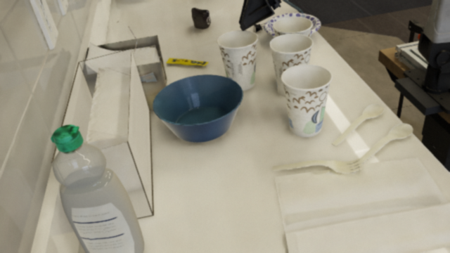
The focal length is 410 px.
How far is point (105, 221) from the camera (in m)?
0.513
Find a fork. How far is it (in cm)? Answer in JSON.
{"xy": [332, 164], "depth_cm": 68.0}
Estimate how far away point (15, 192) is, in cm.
47.5
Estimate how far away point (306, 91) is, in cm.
68.3
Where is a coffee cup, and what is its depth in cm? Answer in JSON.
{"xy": [240, 64], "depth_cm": 86.2}
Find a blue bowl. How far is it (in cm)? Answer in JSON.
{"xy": [191, 98], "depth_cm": 86.0}
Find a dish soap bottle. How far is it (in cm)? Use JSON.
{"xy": [82, 173], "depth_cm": 46.8}
